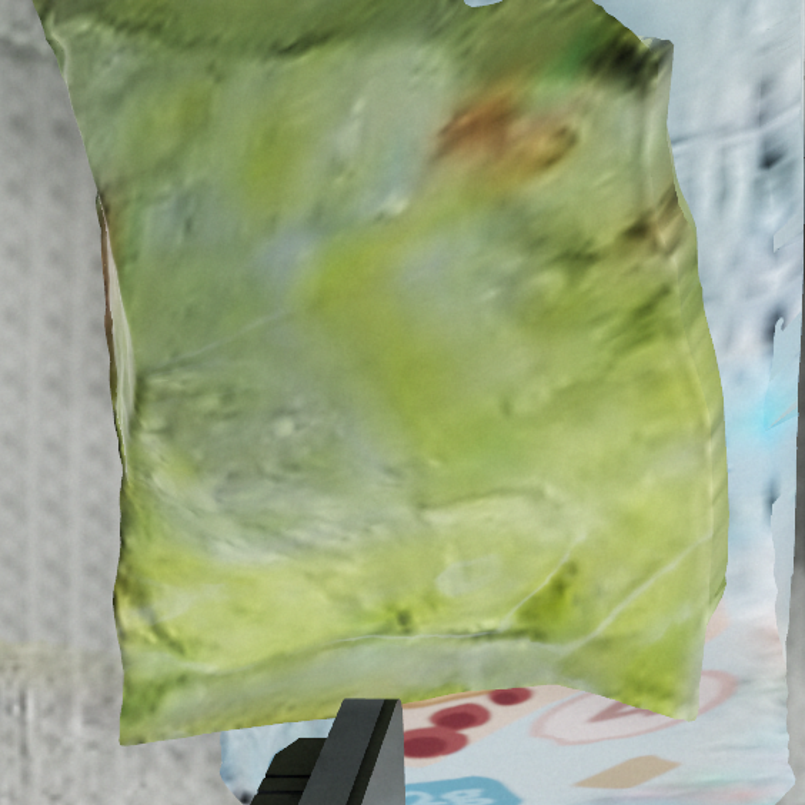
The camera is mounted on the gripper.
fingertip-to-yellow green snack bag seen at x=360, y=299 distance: 7.4 cm
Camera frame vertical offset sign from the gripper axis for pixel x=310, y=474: up
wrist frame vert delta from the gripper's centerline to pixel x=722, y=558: 0.6 cm up
